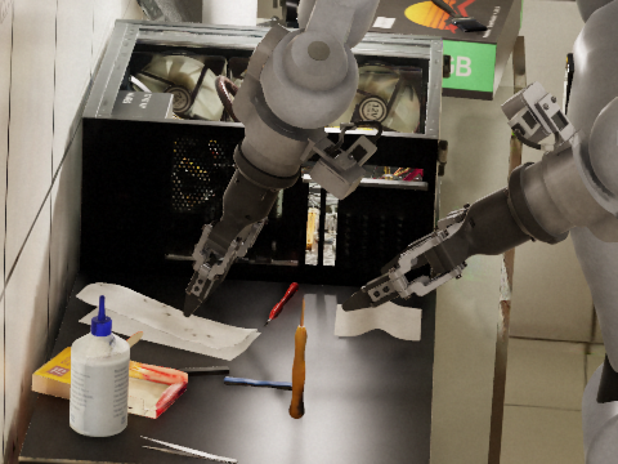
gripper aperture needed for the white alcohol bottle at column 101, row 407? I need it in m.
approx. 0.06 m
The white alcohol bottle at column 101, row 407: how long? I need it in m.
approx. 0.11 m
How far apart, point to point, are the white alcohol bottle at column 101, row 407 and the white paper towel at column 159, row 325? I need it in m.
approx. 0.25 m
